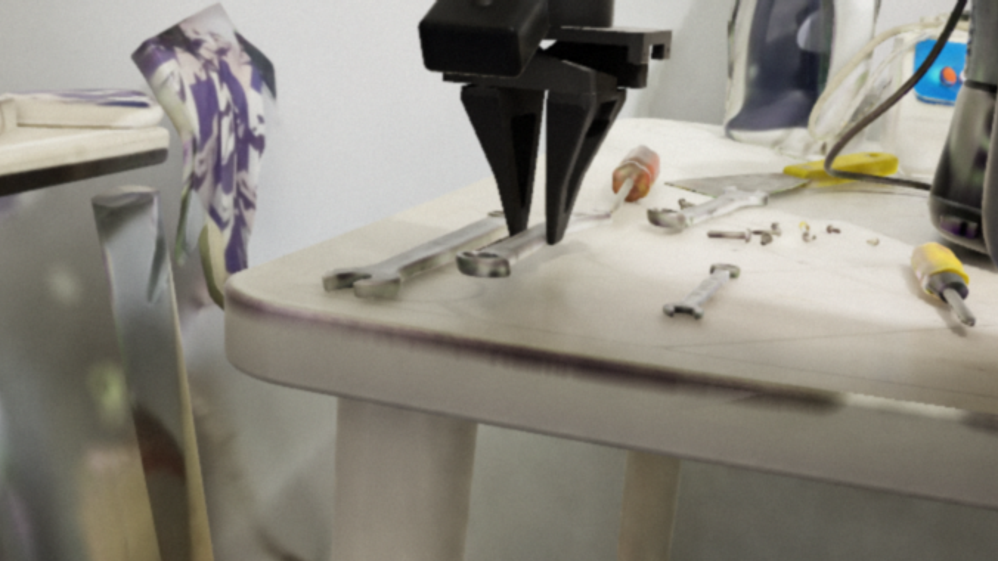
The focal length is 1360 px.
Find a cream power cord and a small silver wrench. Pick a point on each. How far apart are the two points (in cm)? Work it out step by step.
Cream power cord: at (935, 25), depth ≈ 109.4 cm
Small silver wrench: at (707, 287), depth ≈ 63.5 cm
Offset across the image ≈ 35.0 cm
Depth offset = 109.4 − 63.5 = 45.9 cm
Straight-line distance = √(offset across the image² + depth offset²) = √(35.0² + 45.9²) = 57.7 cm
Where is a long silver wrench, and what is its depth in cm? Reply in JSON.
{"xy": [483, 231], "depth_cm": 71.5}
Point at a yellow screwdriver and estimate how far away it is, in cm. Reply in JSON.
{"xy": [944, 272], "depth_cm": 66.0}
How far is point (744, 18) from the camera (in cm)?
117.7
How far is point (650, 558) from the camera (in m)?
1.326
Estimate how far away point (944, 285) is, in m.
0.645
